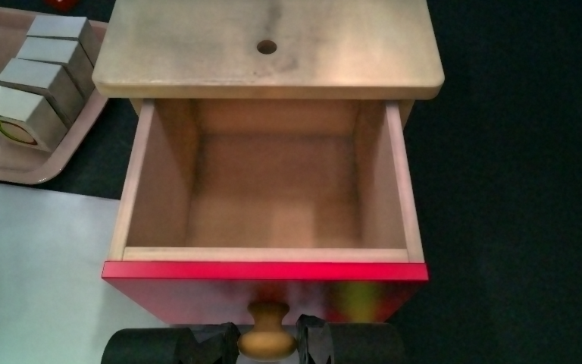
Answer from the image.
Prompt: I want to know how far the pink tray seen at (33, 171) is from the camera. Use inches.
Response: 10.2 in

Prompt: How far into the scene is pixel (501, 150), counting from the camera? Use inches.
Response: 11.3 in

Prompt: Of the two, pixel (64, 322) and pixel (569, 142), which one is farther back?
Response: Pixel (569, 142)

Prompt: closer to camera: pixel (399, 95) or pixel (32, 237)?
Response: Pixel (399, 95)

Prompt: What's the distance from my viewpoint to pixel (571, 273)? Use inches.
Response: 9.6 in

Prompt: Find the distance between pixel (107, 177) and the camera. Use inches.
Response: 10.8 in

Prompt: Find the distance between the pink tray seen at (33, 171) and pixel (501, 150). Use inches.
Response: 12.3 in

